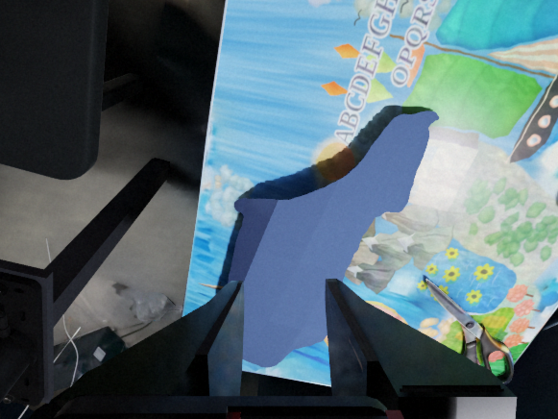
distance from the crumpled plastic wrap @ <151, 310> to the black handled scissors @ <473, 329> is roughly 0.95 meters
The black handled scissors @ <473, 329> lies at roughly 0.41 meters from the camera.
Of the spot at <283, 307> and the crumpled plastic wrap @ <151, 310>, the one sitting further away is the crumpled plastic wrap @ <151, 310>.
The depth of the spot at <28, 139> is 0.45 meters.
